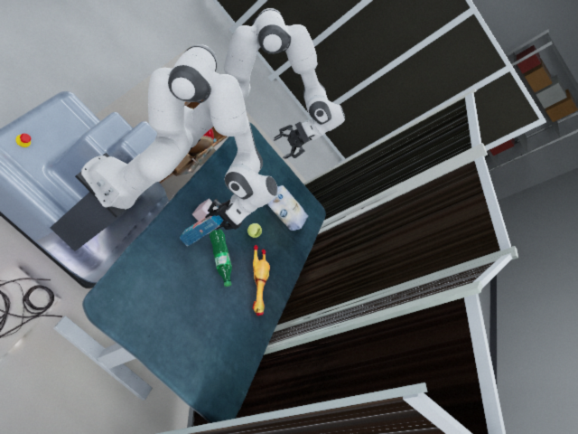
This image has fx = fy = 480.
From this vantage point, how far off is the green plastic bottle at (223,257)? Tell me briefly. Depth: 6.6 ft.
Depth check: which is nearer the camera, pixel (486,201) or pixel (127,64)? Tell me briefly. Pretty sure it's pixel (486,201).
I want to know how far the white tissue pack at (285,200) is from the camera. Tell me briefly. Roughly 8.0 ft.
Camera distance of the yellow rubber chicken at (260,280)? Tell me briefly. It's 7.0 ft away.
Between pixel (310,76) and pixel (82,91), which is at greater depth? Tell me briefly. Pixel (82,91), by depth.
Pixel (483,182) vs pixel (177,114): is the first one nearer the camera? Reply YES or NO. NO
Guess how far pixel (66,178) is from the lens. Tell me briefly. Close to 6.9 ft.
